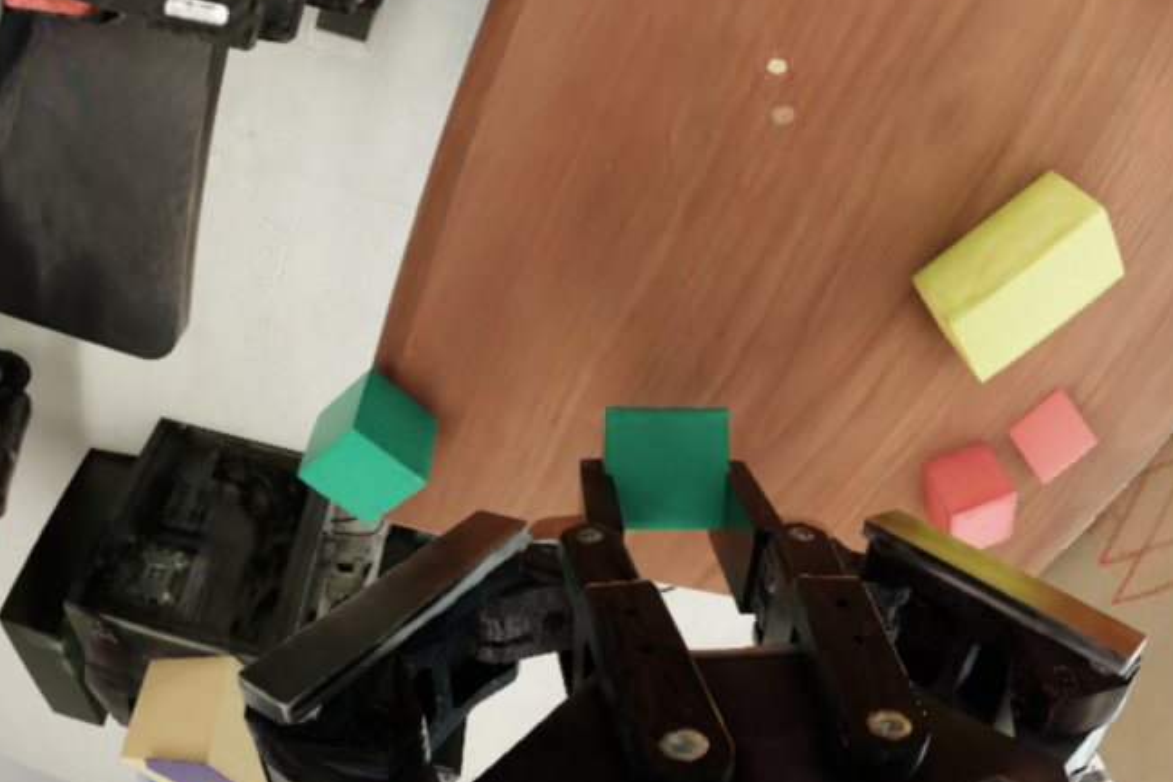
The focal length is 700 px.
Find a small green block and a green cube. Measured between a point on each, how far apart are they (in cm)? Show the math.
Small green block: pixel (653, 461), depth ≈ 15.9 cm
Green cube: pixel (367, 481), depth ≈ 20.1 cm
Difference across the image ≈ 7.9 cm
Depth difference = 20.1 - 15.9 = 4.2 cm
Straight-line distance = √(difference across the image² + depth difference²) = √(7.9² + 4.2²) = 8.9 cm
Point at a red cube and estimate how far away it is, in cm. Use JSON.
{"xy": [969, 497], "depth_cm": 22.5}
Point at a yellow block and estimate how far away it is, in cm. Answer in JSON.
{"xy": [1067, 255], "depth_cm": 15.7}
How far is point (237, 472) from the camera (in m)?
1.165
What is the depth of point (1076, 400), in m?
0.229
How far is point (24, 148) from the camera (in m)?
0.196
